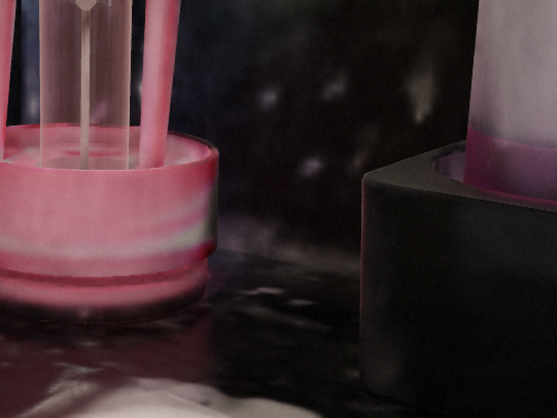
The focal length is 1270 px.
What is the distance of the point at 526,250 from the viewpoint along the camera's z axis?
12.52 inches

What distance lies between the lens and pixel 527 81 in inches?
13.04

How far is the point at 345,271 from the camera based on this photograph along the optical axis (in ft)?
1.55

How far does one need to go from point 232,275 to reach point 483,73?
151 millimetres

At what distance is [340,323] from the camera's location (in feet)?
1.36

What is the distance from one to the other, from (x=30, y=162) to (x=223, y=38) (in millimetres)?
97

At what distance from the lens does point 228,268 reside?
0.47m

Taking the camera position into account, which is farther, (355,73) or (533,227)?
(355,73)

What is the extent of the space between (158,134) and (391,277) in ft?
0.36

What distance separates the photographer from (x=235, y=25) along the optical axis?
1.570 ft

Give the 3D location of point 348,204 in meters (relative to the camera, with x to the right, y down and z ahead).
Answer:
(0.026, -0.002, 0.467)

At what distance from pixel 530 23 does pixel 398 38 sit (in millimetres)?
120

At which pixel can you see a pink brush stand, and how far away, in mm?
(104, 252), 390 mm

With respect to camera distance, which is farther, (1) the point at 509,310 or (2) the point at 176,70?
(2) the point at 176,70

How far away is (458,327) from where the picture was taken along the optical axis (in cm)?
33.3

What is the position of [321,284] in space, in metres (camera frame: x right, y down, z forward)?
(0.016, 0.027, 0.457)

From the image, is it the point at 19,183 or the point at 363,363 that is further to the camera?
the point at 19,183

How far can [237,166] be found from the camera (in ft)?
1.60
